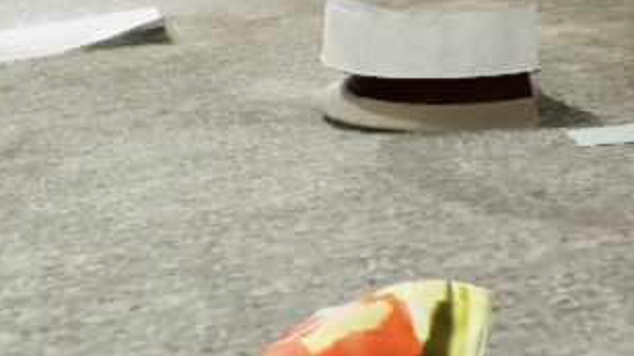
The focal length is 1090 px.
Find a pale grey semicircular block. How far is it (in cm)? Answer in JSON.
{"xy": [412, 66], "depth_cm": 46.4}
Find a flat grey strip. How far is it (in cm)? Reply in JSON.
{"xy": [630, 136], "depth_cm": 42.0}
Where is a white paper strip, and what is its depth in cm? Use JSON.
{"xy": [138, 21], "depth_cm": 83.5}
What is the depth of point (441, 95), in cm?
47.7
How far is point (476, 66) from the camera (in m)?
0.456
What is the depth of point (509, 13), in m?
0.450
